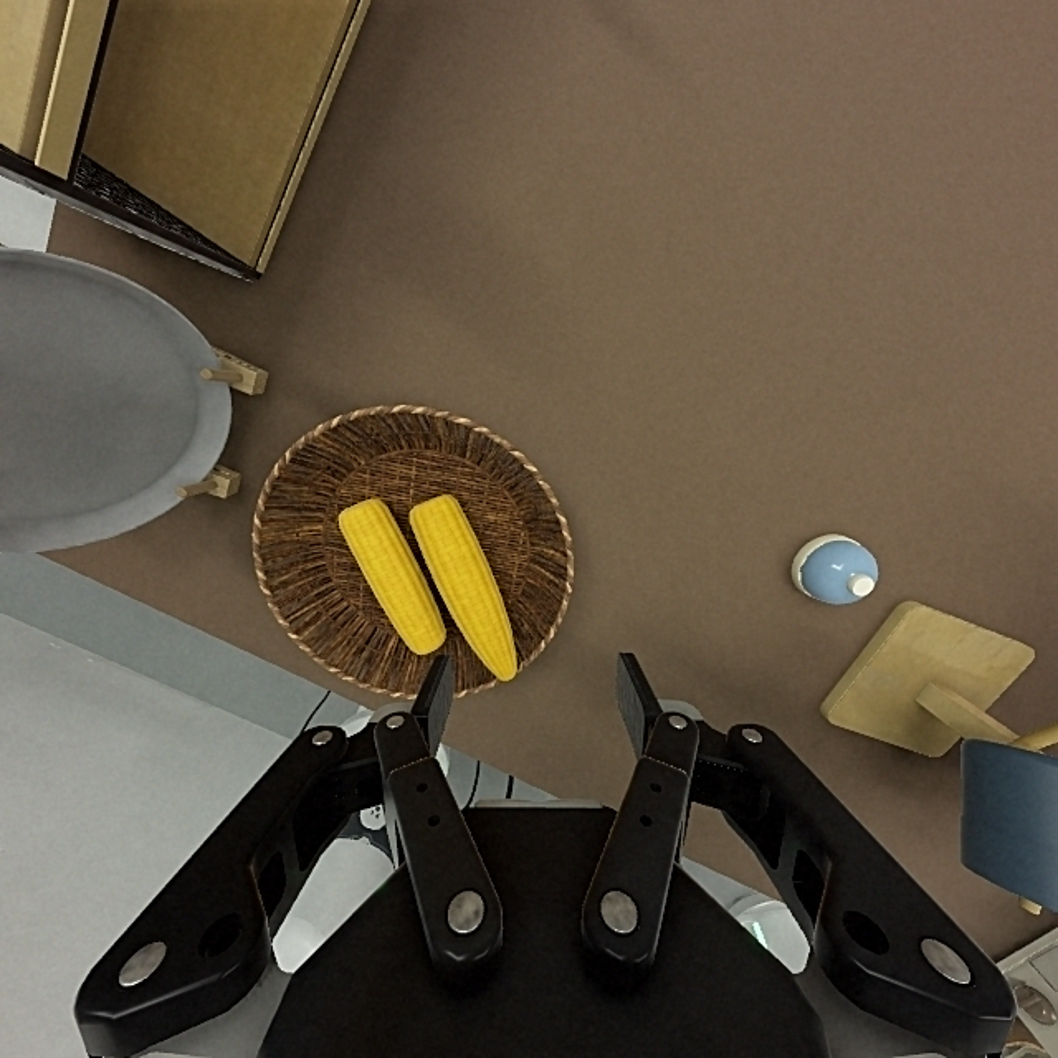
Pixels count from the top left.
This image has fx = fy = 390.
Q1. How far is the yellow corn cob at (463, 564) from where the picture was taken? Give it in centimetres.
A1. The distance between the camera and the yellow corn cob at (463, 564) comes out to 32.2 cm.

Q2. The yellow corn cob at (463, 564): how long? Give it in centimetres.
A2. Judging from the image, the yellow corn cob at (463, 564) is about 17.5 cm long.

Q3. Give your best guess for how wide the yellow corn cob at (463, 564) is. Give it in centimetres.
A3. The estimated width of the yellow corn cob at (463, 564) is 4.6 cm.

